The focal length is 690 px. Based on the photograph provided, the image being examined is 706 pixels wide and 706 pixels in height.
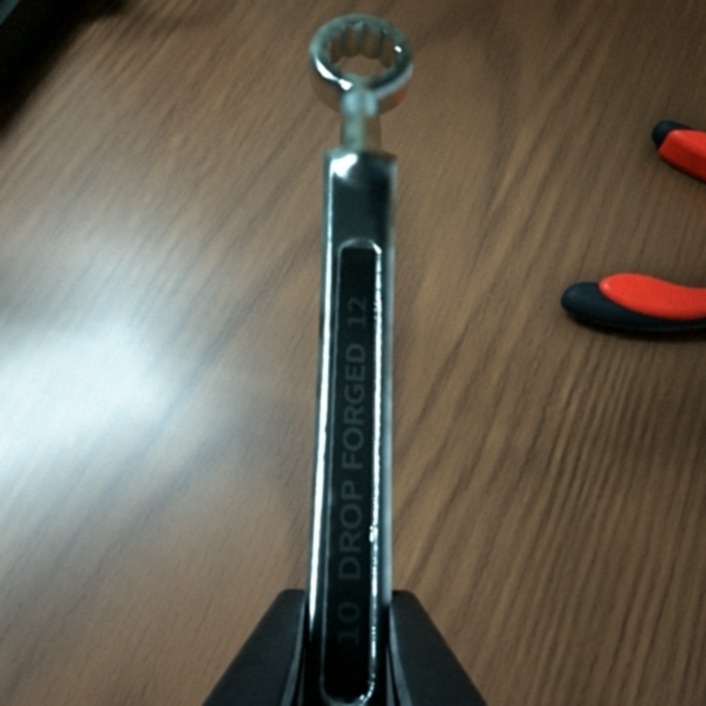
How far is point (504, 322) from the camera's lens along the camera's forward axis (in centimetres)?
25.0

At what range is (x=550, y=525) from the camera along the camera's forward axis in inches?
8.72

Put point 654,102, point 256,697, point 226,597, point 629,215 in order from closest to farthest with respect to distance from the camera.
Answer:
point 256,697 < point 226,597 < point 629,215 < point 654,102

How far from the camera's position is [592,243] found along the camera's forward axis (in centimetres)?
26.3

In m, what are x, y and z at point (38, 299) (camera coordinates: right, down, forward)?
(-0.115, -0.020, 0.252)

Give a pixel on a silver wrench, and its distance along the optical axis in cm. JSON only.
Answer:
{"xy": [349, 443], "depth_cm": 9.0}

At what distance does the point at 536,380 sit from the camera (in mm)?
241

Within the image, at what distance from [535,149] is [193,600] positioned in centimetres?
21.1

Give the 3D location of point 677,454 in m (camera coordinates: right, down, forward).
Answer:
(0.108, 0.034, 0.231)

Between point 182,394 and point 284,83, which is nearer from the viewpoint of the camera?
point 182,394

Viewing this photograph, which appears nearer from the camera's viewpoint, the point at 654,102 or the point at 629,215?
the point at 629,215

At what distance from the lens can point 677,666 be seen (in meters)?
0.21

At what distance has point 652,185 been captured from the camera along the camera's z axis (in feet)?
0.90

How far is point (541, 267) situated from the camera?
0.26 meters

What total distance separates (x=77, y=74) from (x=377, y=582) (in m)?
0.28

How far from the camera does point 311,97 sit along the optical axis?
289mm

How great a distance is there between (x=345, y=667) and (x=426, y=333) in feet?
0.58

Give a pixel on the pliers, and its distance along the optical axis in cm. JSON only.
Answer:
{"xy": [648, 312], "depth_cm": 23.6}

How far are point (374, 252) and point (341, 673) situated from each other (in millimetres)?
56
